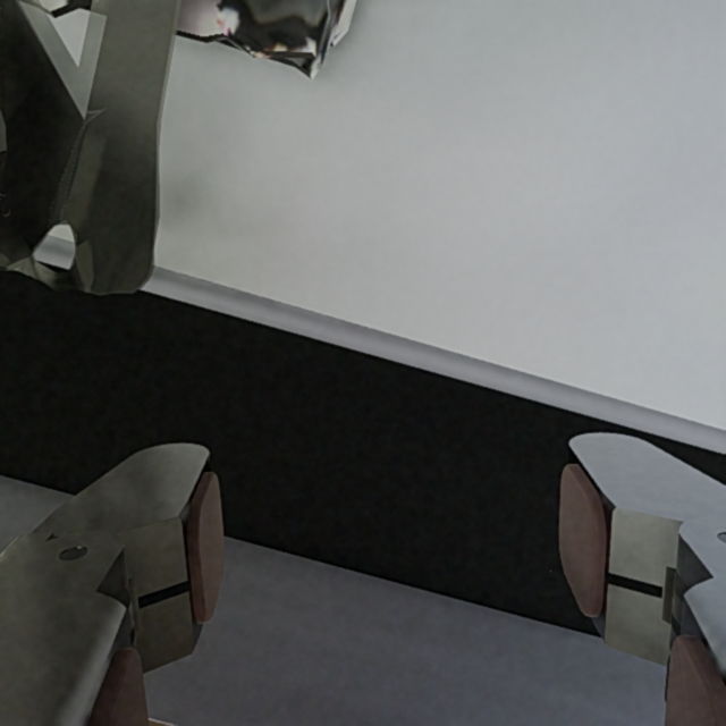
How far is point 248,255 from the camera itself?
0.969 feet

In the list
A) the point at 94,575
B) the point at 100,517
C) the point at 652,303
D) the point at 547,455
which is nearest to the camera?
the point at 94,575

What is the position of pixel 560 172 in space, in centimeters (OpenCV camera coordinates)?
(8.6, -8.3, 28.2)

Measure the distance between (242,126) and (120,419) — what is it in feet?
0.498

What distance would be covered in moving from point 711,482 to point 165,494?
122mm

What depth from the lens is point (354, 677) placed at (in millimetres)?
276

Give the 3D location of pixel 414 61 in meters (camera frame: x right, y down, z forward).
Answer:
(0.022, -0.126, 0.270)

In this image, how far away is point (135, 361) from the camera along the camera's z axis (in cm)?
31.0

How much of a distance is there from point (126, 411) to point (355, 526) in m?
0.129

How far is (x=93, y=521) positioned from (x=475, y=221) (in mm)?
211

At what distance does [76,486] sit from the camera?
33.1cm

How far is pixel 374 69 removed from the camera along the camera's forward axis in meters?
0.271

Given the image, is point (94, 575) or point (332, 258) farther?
point (332, 258)

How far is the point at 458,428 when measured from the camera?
31.7 centimetres

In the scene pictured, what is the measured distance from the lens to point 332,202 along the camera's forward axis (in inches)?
11.32

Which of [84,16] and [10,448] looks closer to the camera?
[84,16]

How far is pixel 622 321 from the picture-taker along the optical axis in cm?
30.1

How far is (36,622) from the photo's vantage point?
9.8 centimetres

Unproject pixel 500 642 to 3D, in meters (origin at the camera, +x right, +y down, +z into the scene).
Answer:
(0.069, 0.140, 0.323)

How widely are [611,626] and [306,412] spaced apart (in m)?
0.198

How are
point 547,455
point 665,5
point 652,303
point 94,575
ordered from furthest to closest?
point 547,455
point 652,303
point 665,5
point 94,575

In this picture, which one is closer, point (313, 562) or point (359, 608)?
point (359, 608)

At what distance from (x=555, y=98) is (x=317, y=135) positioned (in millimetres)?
102
